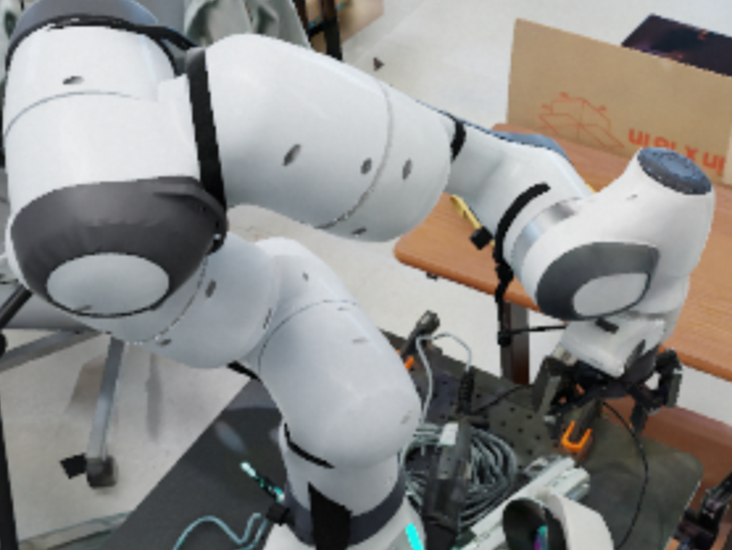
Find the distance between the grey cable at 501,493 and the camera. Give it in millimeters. 1316 millimeters
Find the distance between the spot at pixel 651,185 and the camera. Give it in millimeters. 889 millimeters
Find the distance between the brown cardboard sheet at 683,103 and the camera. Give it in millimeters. 1627 millimeters
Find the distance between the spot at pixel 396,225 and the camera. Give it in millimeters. 766 millimeters
